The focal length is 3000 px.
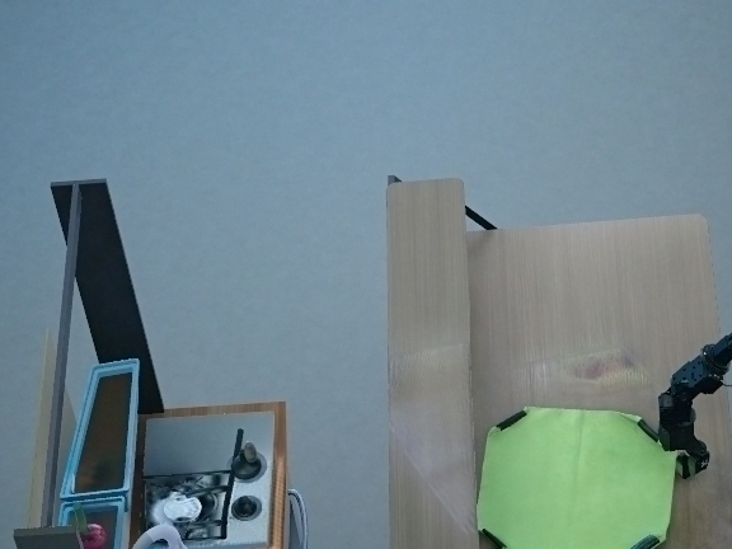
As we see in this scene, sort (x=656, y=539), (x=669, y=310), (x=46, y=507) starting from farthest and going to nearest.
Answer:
(x=669, y=310) → (x=656, y=539) → (x=46, y=507)

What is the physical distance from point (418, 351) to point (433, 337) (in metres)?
0.034

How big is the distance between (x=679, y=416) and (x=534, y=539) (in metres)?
0.289

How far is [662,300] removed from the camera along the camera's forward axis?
4.693 m

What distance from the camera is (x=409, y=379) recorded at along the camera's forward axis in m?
4.481

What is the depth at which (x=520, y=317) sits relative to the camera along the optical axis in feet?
15.426

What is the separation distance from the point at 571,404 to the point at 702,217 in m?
0.427

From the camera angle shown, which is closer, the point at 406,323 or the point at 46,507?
the point at 46,507

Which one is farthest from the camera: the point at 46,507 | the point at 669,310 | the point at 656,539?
the point at 669,310

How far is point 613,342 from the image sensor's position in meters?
4.648

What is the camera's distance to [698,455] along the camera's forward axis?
14.340ft

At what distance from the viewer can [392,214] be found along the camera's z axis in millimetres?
4703

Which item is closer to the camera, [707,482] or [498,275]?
[707,482]

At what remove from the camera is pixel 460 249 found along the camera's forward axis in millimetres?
4639

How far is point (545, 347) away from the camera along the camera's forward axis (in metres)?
4.656

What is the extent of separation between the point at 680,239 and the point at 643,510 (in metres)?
0.536

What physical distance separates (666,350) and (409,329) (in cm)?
40.7

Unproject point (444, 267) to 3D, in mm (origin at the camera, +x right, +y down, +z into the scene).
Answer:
(120, -11, 4619)

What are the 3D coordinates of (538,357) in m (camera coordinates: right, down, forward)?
(0.267, 0.129, 4.644)

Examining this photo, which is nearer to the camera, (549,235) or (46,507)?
(46,507)

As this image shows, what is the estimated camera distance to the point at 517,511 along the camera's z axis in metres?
4.454

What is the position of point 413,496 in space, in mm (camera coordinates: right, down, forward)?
(69, 321, 4337)

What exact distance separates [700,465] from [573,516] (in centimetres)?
20.5
